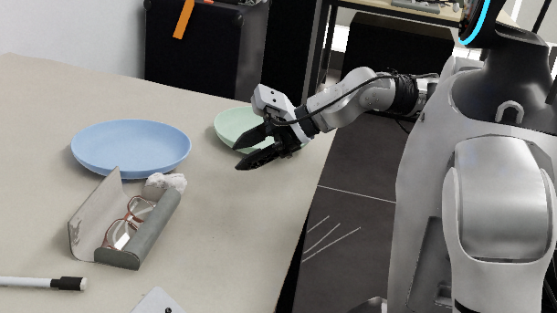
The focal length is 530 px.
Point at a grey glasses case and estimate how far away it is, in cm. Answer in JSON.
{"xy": [91, 216], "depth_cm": 69.9}
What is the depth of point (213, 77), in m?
1.850
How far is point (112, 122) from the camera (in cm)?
95.7
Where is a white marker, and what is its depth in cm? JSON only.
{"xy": [64, 283], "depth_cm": 60.2}
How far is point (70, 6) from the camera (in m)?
1.466
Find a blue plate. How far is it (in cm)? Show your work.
Position in the image: (106, 142)
Edges: (70, 148), (190, 148)
Size in the image = 190 − 70 = 120 px
Physical size ≈ 19.3 cm
Distance = focal length × physical size / size in the image = 530 × 19.3 / 120 = 85.2 cm
